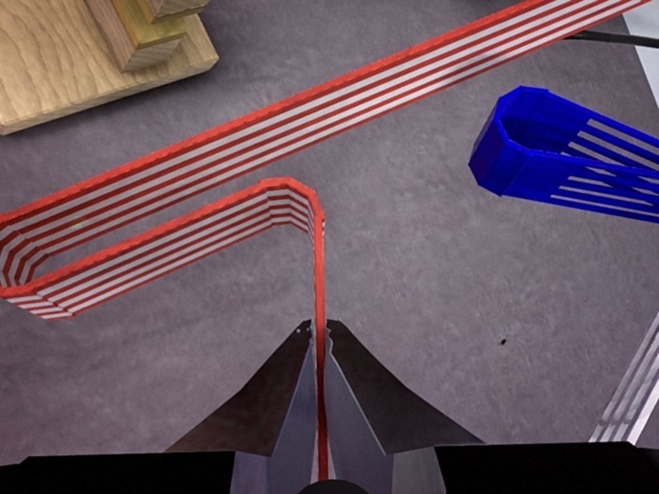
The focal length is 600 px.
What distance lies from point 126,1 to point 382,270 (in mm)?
184

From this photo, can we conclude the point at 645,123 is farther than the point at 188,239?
Yes

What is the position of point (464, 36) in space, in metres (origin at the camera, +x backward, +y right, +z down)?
(-0.159, 0.036, -0.056)

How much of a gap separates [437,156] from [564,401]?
0.184 metres

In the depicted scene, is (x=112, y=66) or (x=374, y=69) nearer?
(x=374, y=69)

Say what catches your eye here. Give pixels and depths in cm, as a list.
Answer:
- warp (303,110): 15.5 cm

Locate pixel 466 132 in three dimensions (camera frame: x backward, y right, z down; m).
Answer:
(-0.387, 0.089, -0.074)

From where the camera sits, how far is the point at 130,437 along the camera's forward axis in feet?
0.824

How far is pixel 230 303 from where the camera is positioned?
284 mm

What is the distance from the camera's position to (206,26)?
300 mm

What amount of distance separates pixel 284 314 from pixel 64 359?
102 mm

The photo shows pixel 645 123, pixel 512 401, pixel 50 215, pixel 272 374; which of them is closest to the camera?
pixel 272 374

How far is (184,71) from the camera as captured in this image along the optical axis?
0.275 metres

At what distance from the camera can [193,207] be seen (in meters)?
0.281

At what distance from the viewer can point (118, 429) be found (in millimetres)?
249

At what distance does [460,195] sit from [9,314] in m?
0.257

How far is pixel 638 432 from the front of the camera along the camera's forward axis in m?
0.129

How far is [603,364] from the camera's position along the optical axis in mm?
426
